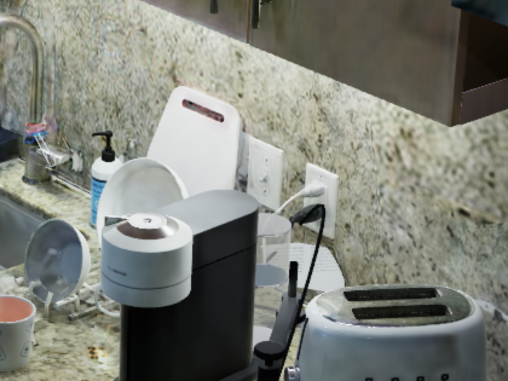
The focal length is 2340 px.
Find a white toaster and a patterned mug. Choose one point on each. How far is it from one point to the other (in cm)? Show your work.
White toaster: at (387, 368), depth ≈ 353.7 cm
Patterned mug: at (11, 344), depth ≈ 375.6 cm
Difference in the image plane ≈ 57.3 cm
Depth difference = 375.6 − 353.7 = 21.9 cm
Total distance = √(difference in the image plane² + depth difference²) = √(57.3² + 21.9²) = 61.3 cm
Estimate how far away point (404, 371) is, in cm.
354.1
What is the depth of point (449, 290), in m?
3.642
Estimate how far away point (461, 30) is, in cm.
319.5
